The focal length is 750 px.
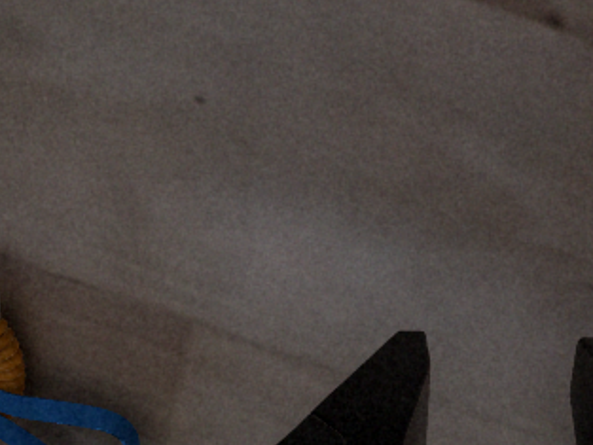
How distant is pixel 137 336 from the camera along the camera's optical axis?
0.19 meters

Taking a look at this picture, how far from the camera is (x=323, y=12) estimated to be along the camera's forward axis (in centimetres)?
15.7

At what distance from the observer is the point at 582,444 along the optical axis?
95 mm

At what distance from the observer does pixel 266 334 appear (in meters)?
0.18

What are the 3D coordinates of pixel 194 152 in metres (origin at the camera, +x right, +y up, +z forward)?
(-0.024, 0.016, 0.172)

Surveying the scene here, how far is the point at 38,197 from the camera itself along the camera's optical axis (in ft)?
0.60

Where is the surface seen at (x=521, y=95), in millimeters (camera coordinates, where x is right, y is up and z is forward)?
(48, 28, 153)

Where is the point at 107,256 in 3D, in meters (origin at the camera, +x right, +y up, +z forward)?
(-0.048, -0.008, 0.185)

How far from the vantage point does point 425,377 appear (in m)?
0.09

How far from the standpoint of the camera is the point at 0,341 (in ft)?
0.62

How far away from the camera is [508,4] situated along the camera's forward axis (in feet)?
0.49

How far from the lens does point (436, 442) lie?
182 mm
